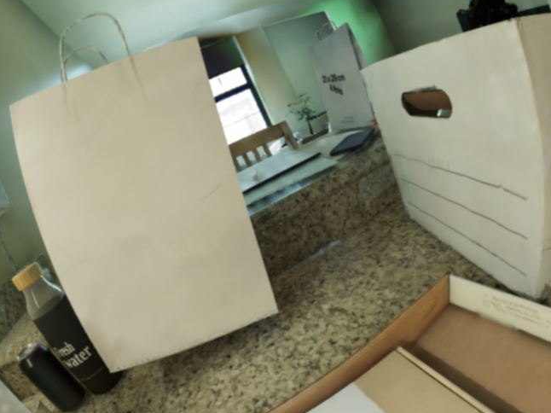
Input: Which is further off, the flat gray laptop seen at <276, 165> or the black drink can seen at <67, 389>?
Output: flat gray laptop
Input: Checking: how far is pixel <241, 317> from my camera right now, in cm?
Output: 34.2
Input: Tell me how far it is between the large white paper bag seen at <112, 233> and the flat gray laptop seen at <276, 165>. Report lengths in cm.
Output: 49.1
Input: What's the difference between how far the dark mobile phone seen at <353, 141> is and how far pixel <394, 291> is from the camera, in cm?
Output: 27.9
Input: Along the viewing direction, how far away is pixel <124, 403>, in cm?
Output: 32.6
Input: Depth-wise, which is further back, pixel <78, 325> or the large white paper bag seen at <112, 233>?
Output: pixel <78, 325>
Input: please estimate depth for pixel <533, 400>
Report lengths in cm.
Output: 13.3
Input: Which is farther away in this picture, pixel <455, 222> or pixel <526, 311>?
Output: pixel <455, 222>
